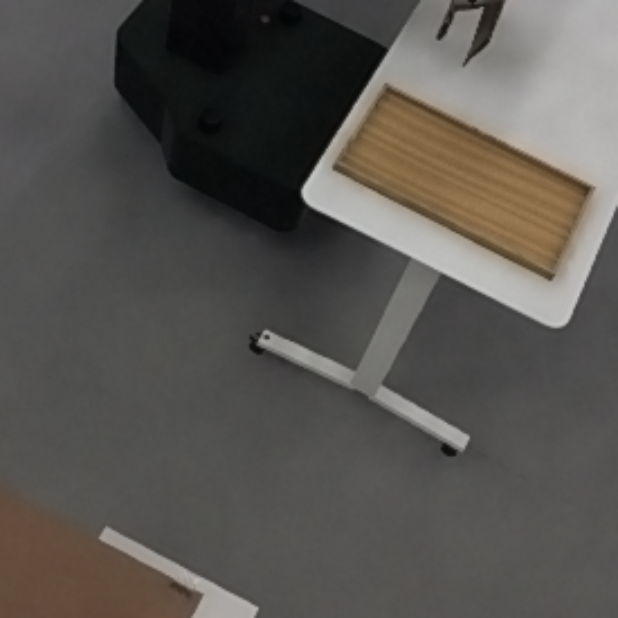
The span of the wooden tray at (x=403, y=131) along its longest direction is 0.49 m.
